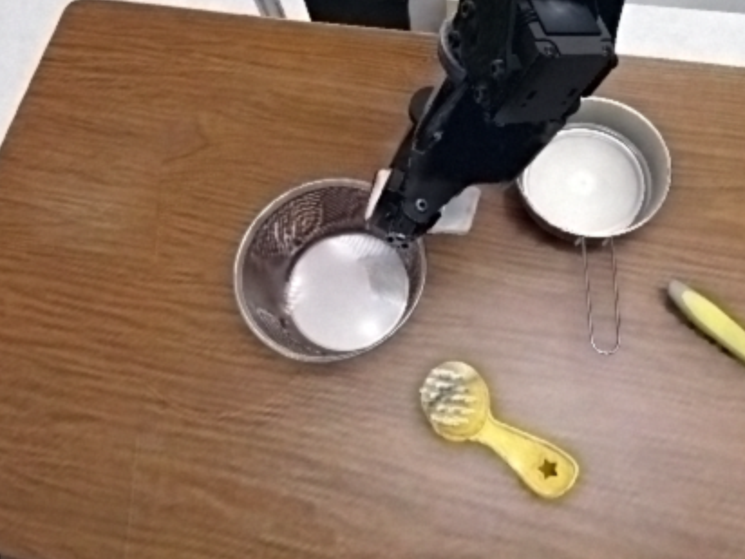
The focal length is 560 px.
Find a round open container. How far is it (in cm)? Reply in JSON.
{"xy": [339, 310], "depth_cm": 36.8}
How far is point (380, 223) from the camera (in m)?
0.28
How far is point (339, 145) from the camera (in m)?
0.41
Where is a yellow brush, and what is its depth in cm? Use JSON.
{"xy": [465, 393], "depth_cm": 34.1}
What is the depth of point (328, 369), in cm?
35.8
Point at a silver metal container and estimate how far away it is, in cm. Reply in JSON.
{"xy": [604, 185], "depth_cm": 38.7}
